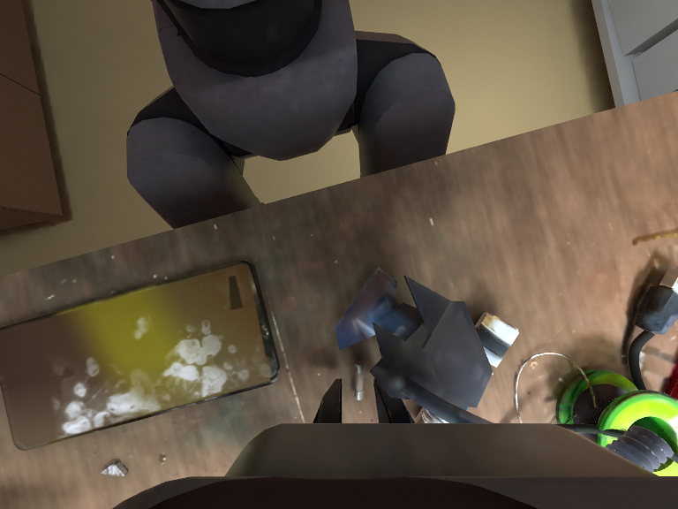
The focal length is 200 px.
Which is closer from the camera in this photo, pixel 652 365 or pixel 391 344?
pixel 391 344

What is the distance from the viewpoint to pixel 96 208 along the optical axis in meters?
0.865

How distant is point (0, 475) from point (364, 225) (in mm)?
257

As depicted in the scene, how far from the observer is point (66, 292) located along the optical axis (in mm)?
120

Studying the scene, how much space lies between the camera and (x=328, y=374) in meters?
0.119

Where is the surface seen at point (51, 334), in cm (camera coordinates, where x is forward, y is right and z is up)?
(11.6, -16.3, -4.5)

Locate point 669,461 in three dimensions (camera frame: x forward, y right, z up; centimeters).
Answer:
(9.8, 15.9, -9.9)

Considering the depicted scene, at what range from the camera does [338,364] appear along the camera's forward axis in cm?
11.9

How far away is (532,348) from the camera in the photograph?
119mm

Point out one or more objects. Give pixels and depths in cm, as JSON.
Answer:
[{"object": "dark grey angular block", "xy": [450, 352], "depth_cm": 7.5}, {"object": "thin angular plate", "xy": [360, 320], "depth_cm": 11.4}, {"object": "stained phone screen", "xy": [76, 385], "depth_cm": 11.6}]

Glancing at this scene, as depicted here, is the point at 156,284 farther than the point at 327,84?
No

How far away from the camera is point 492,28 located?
869 mm

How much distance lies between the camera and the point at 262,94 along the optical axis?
138 mm

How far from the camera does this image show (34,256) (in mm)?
864

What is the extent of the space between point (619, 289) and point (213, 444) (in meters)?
0.253

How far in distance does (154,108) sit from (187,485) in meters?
0.262

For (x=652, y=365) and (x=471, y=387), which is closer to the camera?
(x=471, y=387)

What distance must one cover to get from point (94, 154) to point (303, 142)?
1254 mm
